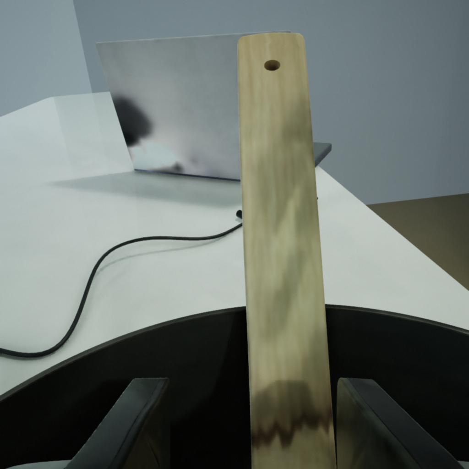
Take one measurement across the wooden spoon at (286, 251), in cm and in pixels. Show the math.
True span ~ 2.2 cm
Edge pixels: (243, 253), (321, 250)
Span in pixels = sqrt((321 - 243)**2 + (253 - 250)**2) = 78 px
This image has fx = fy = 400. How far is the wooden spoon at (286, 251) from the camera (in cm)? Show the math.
Distance = focal length * true span / span in pixels = 400 * 2.2 / 78 = 11.3 cm
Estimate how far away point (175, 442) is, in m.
0.12
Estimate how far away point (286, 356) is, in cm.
10.1
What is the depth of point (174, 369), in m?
0.11
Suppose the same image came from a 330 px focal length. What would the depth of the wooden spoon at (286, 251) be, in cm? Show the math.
Distance = focal length * true span / span in pixels = 330 * 2.2 / 78 = 9.3 cm
